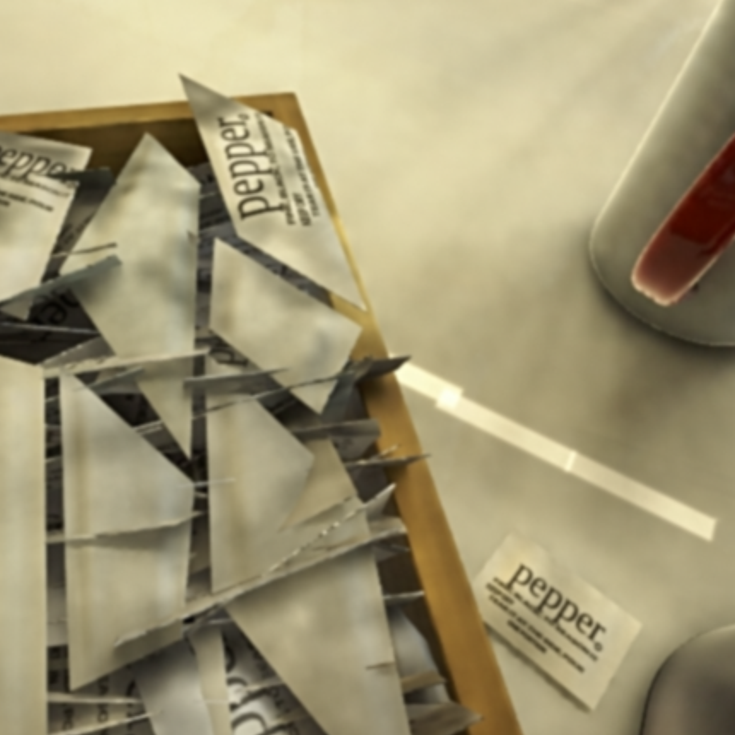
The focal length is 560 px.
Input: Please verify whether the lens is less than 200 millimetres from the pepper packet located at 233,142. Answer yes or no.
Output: yes
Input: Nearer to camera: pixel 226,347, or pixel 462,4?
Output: pixel 226,347
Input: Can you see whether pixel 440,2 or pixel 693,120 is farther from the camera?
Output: pixel 440,2
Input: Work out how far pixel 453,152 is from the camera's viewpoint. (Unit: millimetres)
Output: 259 millimetres
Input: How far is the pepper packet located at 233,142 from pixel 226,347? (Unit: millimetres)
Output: 50 millimetres
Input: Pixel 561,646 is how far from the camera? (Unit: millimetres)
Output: 141 millimetres
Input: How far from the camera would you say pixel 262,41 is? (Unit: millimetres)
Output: 288 millimetres
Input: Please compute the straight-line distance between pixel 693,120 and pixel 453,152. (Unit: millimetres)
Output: 99 millimetres
